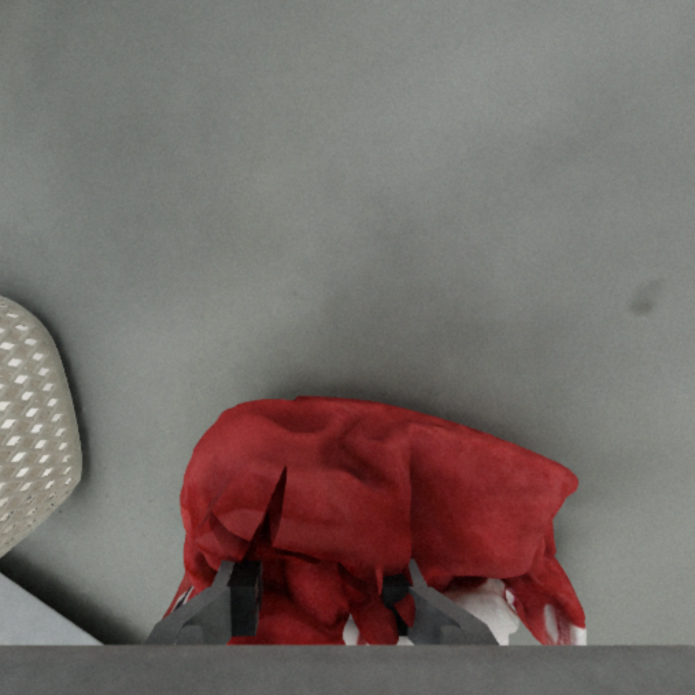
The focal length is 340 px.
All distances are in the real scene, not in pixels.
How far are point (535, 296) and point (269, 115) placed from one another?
0.143m

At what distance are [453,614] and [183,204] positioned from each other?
21.6cm

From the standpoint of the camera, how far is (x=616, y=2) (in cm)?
13.1

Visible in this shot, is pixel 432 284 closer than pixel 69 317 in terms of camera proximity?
Yes

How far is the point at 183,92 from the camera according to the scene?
16.9 centimetres

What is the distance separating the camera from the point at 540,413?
0.169 m

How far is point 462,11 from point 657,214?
101 mm

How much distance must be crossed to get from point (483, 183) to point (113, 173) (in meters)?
0.196

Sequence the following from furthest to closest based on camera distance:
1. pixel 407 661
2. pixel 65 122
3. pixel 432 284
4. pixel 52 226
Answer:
pixel 52 226 > pixel 65 122 > pixel 432 284 > pixel 407 661

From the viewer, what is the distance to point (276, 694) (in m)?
0.063

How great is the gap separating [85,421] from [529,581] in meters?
0.314

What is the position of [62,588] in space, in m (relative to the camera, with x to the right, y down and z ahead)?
(-0.339, 0.284, 0.343)

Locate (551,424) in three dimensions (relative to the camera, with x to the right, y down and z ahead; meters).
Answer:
(0.090, 0.037, 0.169)

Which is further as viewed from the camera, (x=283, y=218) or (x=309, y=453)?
(x=283, y=218)

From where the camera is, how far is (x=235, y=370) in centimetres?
20.4

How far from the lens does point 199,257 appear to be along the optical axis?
0.624 ft

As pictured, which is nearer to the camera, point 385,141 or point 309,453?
point 309,453

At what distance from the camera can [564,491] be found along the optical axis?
0.132m

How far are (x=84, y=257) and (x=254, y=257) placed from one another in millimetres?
127

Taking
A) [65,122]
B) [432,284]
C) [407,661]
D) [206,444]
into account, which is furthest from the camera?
[65,122]

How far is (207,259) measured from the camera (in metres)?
0.189

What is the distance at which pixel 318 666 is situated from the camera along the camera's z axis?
0.230ft

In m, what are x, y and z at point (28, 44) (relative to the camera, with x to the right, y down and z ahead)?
(-0.181, -0.167, 0.182)
